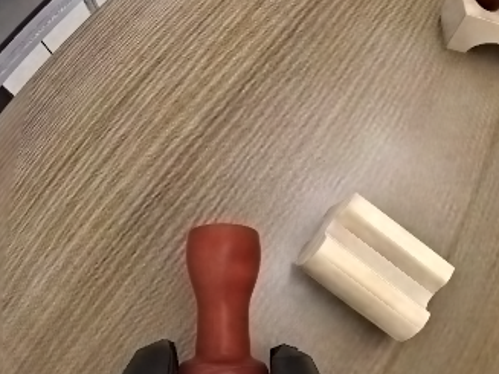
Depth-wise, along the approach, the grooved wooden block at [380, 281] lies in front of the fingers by 1.4 cm.
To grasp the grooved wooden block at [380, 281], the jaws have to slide right.
